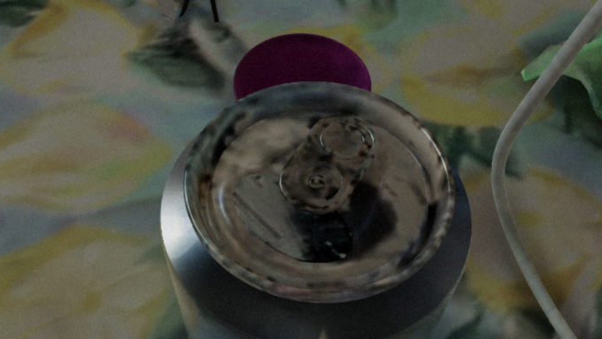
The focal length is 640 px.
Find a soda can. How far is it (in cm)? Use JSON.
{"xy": [314, 300], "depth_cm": 11.4}
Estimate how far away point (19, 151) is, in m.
0.279
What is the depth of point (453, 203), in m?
0.126
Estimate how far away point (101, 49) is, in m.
0.315
